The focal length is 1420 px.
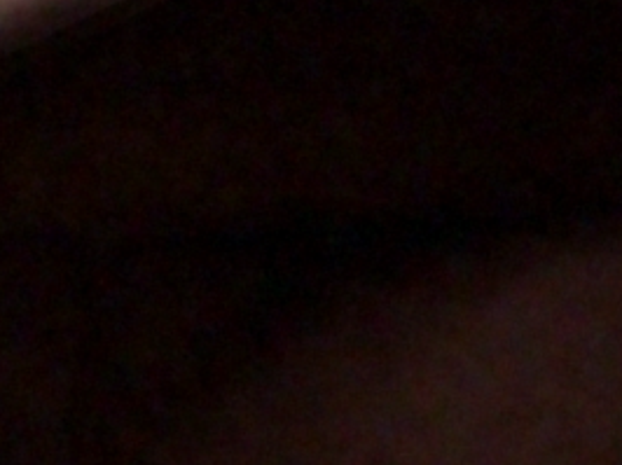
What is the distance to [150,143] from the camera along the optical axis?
0.406 metres

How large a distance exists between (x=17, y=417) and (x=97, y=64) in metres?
0.112

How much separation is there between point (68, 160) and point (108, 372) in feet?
0.211

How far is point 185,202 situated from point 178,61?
66 mm

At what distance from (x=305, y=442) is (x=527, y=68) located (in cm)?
12.2

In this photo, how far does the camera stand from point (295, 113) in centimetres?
39.4

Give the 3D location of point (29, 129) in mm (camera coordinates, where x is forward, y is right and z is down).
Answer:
(401, -79, -28)

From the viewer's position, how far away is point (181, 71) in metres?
0.379

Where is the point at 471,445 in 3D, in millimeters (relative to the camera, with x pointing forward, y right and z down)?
(399, 45, 60)

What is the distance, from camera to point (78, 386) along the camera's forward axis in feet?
1.387

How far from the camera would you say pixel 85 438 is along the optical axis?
0.413 metres

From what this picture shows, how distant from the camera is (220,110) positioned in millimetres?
394

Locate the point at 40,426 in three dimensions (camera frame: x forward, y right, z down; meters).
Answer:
(0.417, -0.080, 0.057)

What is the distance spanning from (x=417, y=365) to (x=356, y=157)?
6.3 centimetres

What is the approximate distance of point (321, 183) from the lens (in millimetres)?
423

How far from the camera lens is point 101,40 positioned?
14.54 inches

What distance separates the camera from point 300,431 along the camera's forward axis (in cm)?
40.7
